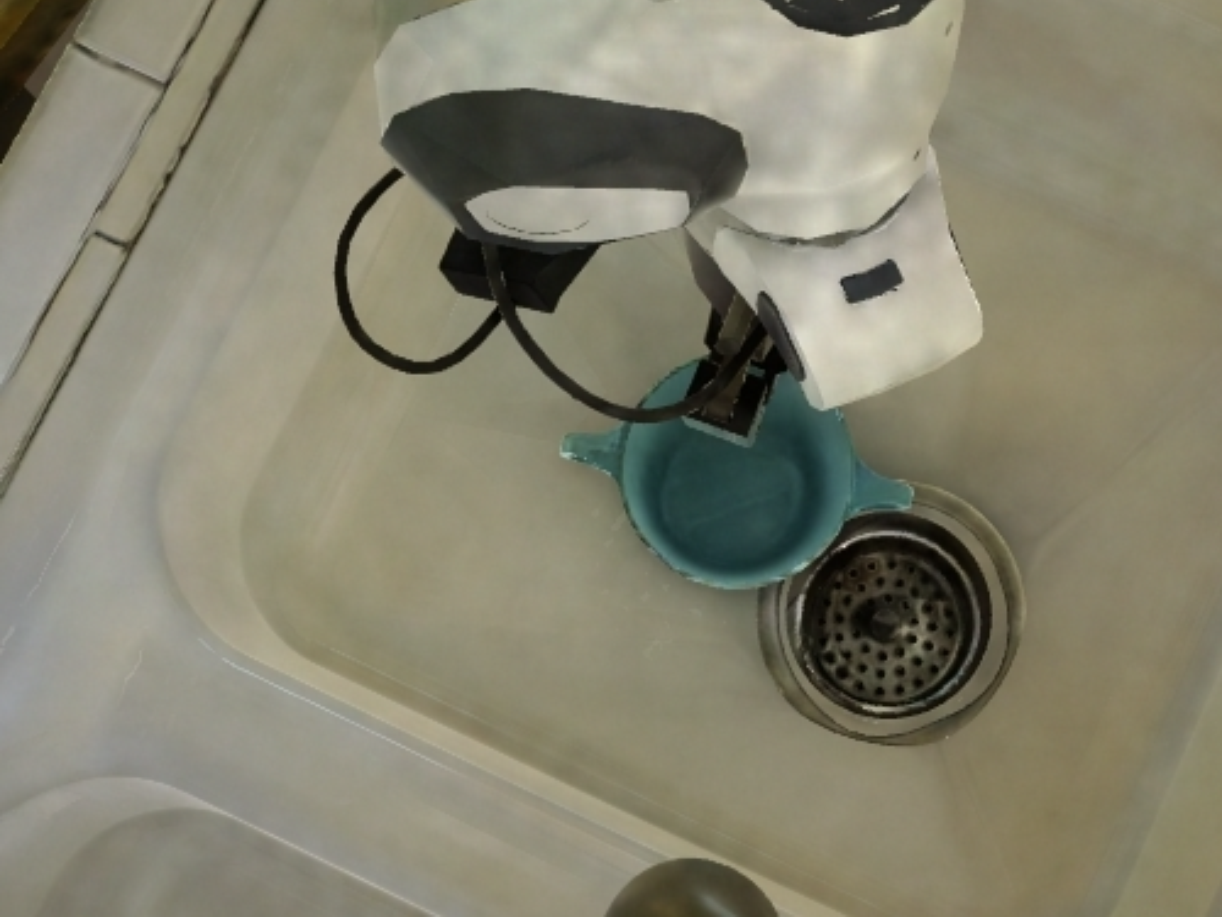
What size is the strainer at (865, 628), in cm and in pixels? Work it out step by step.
Real size ≈ 6.8 cm
Edge pixels: (809, 628), (962, 628)
Apparent size = 962 - 809 = 153 px
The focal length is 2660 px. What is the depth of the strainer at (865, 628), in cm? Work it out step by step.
Distance = focal length × real size / apparent size = 2660 × 6.8 / 153 = 118.2 cm
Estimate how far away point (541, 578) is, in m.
1.15
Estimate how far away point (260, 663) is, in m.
0.97
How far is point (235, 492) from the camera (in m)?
1.09
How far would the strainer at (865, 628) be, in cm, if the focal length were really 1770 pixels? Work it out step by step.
Distance = focal length × real size / apparent size = 1770 × 6.8 / 153 = 78.7 cm
